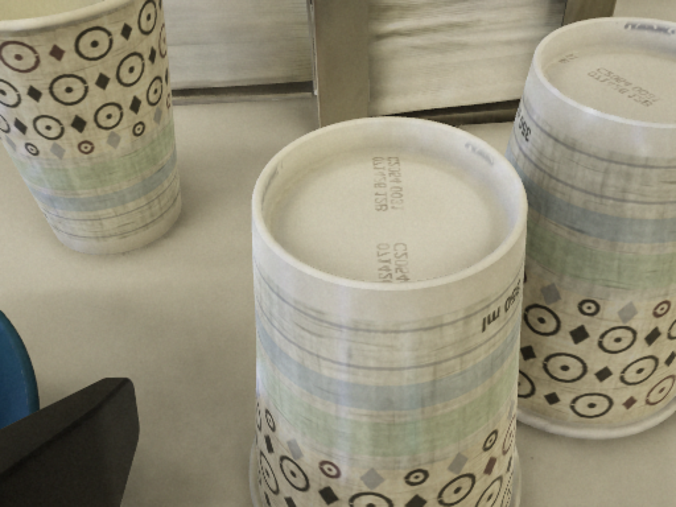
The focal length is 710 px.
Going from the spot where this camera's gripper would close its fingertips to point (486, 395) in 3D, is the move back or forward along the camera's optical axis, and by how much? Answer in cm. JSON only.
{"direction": "forward", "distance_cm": 5.4}

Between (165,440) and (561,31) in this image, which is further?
(165,440)

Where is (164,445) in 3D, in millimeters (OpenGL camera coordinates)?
(-59, -66, -242)

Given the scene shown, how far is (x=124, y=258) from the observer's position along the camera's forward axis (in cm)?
31.2

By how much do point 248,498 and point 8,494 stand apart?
0.529 ft

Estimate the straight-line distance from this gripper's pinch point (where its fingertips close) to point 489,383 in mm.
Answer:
57

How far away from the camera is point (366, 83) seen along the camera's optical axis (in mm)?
346

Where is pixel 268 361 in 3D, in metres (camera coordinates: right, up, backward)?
(-0.016, -0.026, -0.168)

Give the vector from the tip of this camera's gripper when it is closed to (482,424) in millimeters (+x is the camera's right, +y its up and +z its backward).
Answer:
(22, -18, -60)

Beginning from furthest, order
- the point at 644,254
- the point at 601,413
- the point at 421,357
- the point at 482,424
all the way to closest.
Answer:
the point at 601,413 > the point at 644,254 > the point at 482,424 > the point at 421,357

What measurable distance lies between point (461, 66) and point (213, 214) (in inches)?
5.67

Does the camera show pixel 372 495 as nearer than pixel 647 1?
Yes

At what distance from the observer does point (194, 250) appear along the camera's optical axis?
0.31 metres

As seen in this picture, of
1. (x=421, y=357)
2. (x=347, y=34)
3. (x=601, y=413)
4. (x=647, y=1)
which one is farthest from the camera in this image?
(x=647, y=1)

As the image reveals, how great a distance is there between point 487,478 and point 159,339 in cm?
14.4

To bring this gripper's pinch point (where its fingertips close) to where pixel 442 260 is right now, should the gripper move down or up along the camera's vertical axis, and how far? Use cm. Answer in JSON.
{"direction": "up", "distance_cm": 2.2}

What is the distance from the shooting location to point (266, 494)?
21.1cm

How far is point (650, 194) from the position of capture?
0.18 m

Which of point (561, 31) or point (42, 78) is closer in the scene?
point (561, 31)

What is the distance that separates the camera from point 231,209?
334 millimetres

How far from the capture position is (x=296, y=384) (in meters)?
0.16

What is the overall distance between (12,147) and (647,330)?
0.24m

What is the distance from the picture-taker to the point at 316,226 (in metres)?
0.16

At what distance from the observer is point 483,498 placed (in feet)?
0.62

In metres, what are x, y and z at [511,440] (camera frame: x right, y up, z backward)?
(0.047, -0.051, -0.194)

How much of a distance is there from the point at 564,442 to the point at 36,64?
218 mm

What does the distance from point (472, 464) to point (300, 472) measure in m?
0.04
